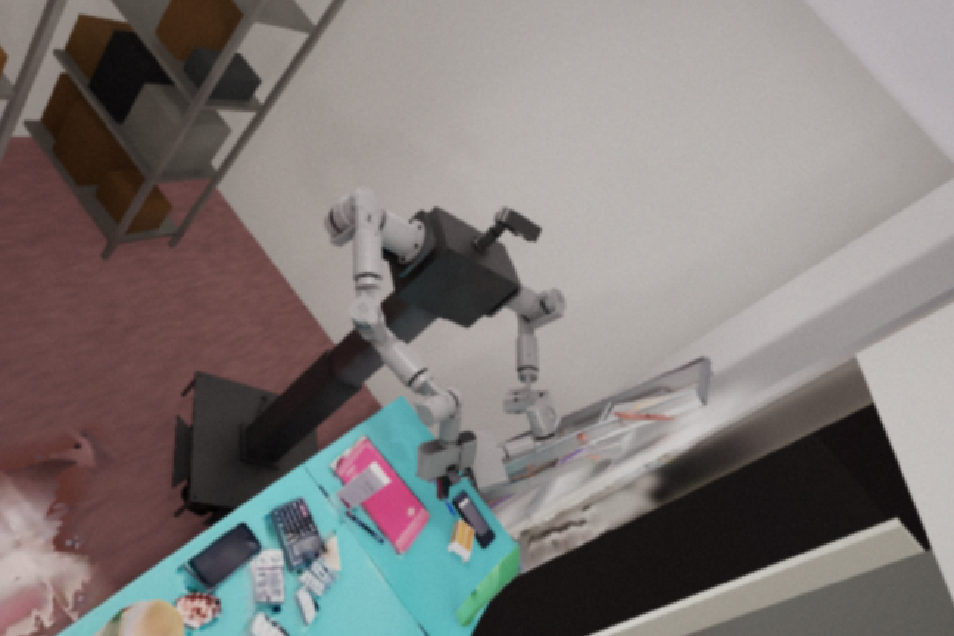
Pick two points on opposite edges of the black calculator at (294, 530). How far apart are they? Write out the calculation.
Actual size ≈ 14.3 cm
Edge pixels: (283, 503), (307, 562)
Size in the image = sqrt((307 - 283)^2 + (562 - 503)^2) = 64 px
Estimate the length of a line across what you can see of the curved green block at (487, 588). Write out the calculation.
Actual size ≈ 23.7 cm
Edge pixels: (457, 620), (519, 556)
Size in the image = sqrt((519 - 457)^2 + (620 - 556)^2) = 89 px
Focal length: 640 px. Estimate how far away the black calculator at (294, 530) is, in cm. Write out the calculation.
Distance from the camera = focal length * actual size / size in the image = 640 * 14.3 / 64 = 143.0 cm
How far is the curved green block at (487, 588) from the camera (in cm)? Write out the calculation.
Distance from the camera = focal length * actual size / size in the image = 640 * 23.7 / 89 = 170.4 cm
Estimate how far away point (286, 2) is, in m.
2.525
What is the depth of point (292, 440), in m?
2.444
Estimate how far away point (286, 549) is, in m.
1.407
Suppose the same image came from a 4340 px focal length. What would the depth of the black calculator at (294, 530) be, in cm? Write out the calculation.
Distance from the camera = focal length * actual size / size in the image = 4340 * 14.3 / 64 = 969.7 cm
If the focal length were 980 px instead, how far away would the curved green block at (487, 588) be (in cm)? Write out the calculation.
Distance from the camera = focal length * actual size / size in the image = 980 * 23.7 / 89 = 261.0 cm
